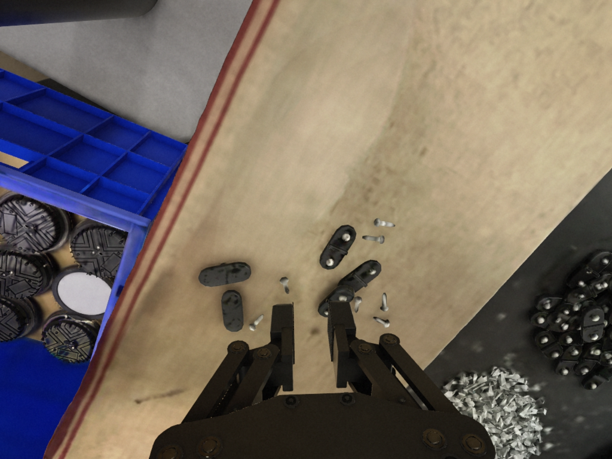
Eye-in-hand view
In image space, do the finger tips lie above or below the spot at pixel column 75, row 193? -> below
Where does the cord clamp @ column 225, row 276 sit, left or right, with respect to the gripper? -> left
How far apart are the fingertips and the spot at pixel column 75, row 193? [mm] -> approximately 447 millimeters
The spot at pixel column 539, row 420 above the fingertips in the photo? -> no
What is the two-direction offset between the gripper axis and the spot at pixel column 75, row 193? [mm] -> left 272 millimeters; down 86 millimeters
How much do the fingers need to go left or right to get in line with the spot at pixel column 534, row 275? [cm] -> right 11.1 centimeters
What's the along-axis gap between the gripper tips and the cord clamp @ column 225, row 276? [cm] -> approximately 1.6 centimeters
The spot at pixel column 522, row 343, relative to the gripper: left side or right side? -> right
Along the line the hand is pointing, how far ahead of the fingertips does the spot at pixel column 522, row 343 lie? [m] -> approximately 0.025 meters
